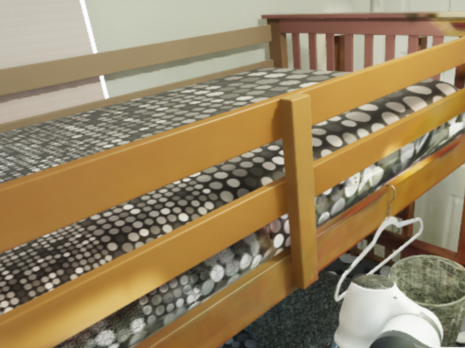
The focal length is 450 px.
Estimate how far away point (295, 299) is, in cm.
171.3
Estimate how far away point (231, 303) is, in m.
0.799
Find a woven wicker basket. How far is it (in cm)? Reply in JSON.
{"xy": [462, 302], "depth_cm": 143.2}
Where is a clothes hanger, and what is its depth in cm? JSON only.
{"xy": [392, 221], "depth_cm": 118.9}
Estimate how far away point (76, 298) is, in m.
0.570
